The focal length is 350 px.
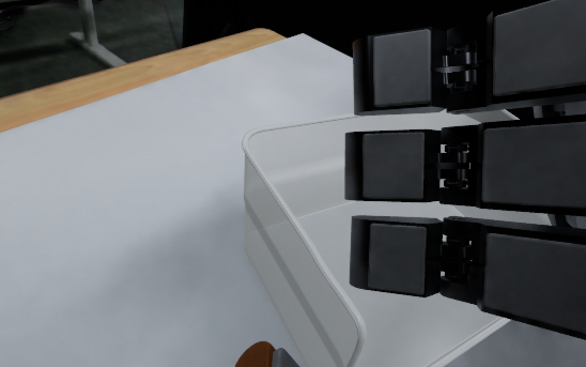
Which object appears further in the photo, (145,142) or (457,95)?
(145,142)

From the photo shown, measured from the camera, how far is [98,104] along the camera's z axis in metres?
0.327

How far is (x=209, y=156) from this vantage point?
31.2cm

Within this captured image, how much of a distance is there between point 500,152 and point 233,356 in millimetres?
167

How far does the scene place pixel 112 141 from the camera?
0.970 ft

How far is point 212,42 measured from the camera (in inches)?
20.67

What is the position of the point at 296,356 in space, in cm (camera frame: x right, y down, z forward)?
(0.2, 10.2, 20.6)

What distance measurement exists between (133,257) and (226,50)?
0.378m

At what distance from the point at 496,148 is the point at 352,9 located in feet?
5.200

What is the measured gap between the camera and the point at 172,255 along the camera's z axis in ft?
0.765

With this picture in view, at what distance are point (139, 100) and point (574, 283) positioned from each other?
35.4cm

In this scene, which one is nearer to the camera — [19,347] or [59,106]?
[19,347]

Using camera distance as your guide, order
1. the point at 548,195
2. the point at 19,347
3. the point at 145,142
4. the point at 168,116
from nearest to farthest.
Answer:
the point at 548,195 < the point at 19,347 < the point at 145,142 < the point at 168,116

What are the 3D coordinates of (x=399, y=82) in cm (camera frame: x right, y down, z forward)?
(3.9, -3.7, 13.4)

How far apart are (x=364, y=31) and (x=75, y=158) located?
147.7 centimetres

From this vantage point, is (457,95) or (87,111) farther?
(87,111)

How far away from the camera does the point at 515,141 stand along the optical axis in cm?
12.2

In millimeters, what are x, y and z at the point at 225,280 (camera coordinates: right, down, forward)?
(-45, 64, 229)

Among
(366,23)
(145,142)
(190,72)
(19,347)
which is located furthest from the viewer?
(366,23)

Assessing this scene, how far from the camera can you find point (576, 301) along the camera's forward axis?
110 millimetres

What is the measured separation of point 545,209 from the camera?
0.119 metres

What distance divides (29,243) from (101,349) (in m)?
0.087

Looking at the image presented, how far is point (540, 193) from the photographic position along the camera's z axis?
11.8 cm
